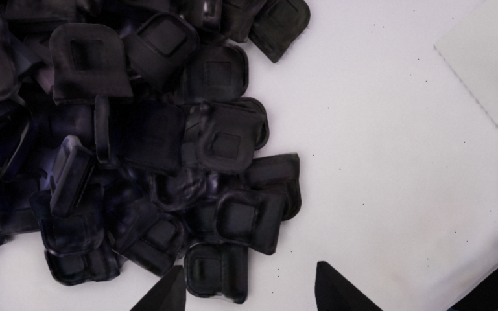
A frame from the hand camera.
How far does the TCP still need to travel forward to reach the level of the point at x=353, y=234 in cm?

10.0 cm

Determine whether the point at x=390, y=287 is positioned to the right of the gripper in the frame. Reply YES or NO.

YES

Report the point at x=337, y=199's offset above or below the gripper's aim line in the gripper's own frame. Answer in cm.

Down: 3.7 cm

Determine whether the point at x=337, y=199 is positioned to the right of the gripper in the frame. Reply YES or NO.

YES

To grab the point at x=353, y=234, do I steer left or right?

Right

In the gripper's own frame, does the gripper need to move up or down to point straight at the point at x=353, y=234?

Down

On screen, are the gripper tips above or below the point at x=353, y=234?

Below

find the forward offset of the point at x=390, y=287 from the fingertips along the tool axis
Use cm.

8.6 cm

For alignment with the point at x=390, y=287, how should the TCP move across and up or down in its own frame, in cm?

Right: 10.3 cm, then down: 9.7 cm

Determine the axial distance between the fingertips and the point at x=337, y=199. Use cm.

11.0 cm

